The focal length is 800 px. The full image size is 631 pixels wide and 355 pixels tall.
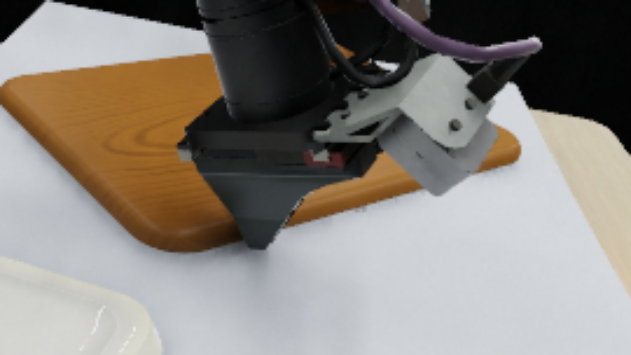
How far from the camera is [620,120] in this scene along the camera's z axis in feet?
6.149

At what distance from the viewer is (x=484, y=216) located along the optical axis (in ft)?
1.975

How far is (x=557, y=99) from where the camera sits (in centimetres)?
184.2

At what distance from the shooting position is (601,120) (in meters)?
1.884

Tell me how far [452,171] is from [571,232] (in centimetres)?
27.4

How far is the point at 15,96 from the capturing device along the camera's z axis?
1.922 ft

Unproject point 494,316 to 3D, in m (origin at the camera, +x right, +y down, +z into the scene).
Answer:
(0.103, 0.083, 0.489)

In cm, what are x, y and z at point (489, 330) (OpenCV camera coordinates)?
(9.7, 8.9, 47.6)

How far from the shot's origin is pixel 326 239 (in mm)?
526

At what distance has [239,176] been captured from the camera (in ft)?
1.434

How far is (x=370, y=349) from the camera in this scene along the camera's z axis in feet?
1.427

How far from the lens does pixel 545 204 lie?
640mm

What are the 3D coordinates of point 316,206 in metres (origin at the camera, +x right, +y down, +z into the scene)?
(-0.001, 0.020, 0.538)
